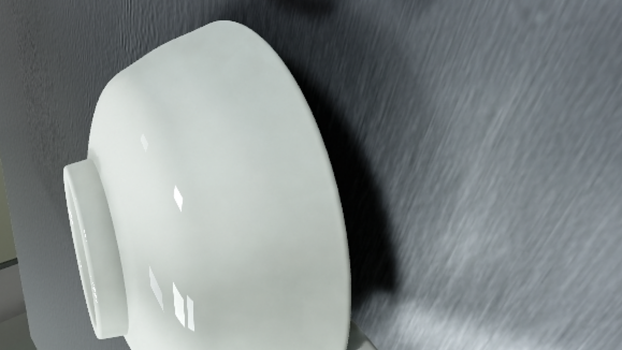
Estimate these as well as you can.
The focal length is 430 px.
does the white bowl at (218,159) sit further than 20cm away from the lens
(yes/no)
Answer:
No.
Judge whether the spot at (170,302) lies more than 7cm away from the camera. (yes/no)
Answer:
Yes.
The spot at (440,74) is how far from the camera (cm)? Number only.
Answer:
11.1
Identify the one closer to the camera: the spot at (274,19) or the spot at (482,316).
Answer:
spot at (482,316)
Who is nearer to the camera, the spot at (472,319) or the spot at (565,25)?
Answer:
spot at (565,25)
